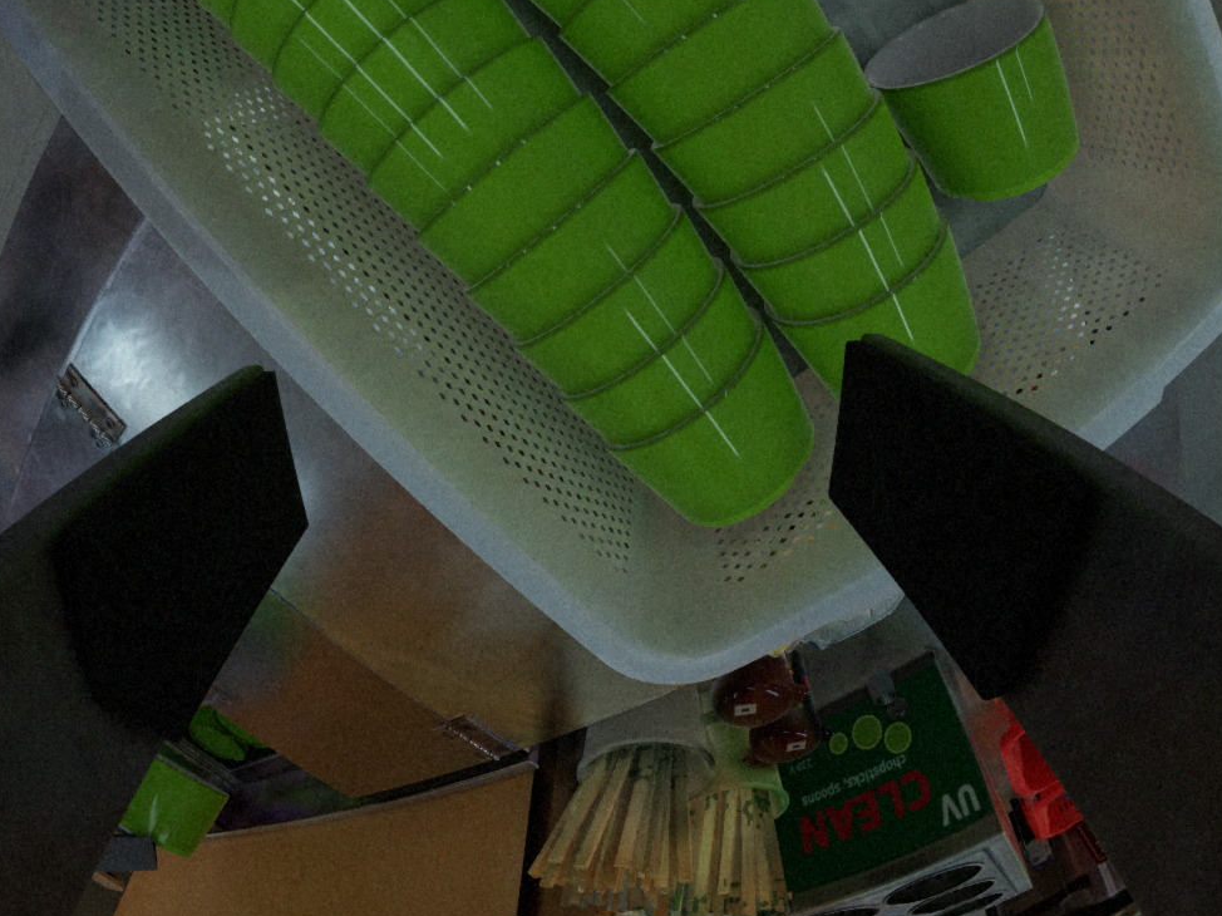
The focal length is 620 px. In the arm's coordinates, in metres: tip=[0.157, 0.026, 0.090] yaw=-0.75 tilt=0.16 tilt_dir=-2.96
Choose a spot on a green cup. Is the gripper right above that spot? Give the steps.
Green cup: at (946, 68)
Going straight down, the gripper lands at: (591, 229)
Gap right in the picture ≈ 0.211 m
Gap up in the picture ≈ 0.087 m
Picture right, in the arm's axes = (cos(yaw), sin(yaw)) = (cos(-0.75), sin(-0.75)) = (0.732, -0.682)
Picture up, in the arm's axes = (-sin(yaw), cos(yaw)) = (0.682, 0.732)
Move = gap right × picture right + gap up × picture up = 0.211 × (0.732, -0.682) + 0.087 × (0.682, 0.732) = (0.214, -0.080) m
New position = tip + move = (0.157, 0.026) + (0.214, -0.080) = (0.371, -0.054) m
Distance to move = √(0.214² + (-0.080)²) = 0.228 m
Lined up (within 0.02 m)? 0.228 ≥ 0.02, so no
